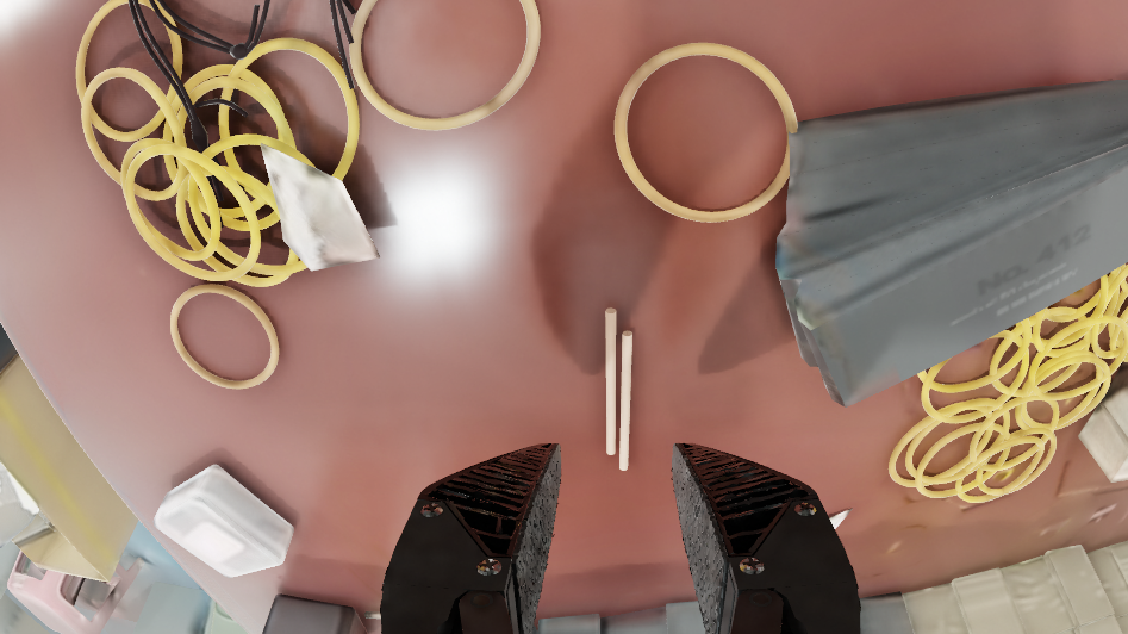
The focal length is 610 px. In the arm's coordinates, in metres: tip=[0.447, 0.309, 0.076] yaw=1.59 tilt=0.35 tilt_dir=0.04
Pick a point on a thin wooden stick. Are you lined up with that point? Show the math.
Thin wooden stick: pixel (627, 354)
Going straight down, the gripper lands at: (615, 401)
Gap right in the picture ≈ 0.003 m
Gap up in the picture ≈ 0.020 m
Picture right, in the arm's axes = (cos(yaw), sin(yaw)) = (cos(1.59), sin(1.59)) = (-0.019, 1.000)
Picture up, in the arm's axes = (-sin(yaw), cos(yaw)) = (-1.000, -0.019)
Move = gap right × picture right + gap up × picture up = 0.003 × (-0.019, 1.000) + 0.020 × (-1.000, -0.019) = (-0.020, 0.003) m
Target = tip + move = (0.447, 0.309) + (-0.020, 0.003) = (0.427, 0.312) m
Distance to move = √((-0.020)² + 0.003²) = 0.02022 m
Lined up (within 0.02 m)? 0.02022 ≥ 0.02, so no
